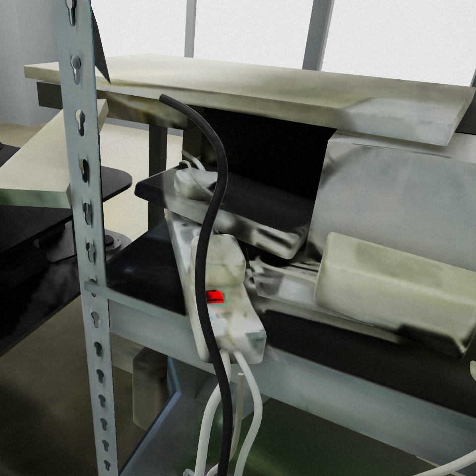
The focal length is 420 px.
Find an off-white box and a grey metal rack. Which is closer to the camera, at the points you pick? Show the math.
Off-white box: at (389, 278), depth ≈ 32.1 cm
Grey metal rack: at (146, 283), depth ≈ 40.0 cm
Depths: 32.1 < 40.0
Answer: off-white box
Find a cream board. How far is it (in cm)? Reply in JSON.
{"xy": [349, 102], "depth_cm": 43.6}
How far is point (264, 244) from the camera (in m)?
0.419
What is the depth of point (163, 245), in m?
0.468
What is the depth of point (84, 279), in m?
0.401
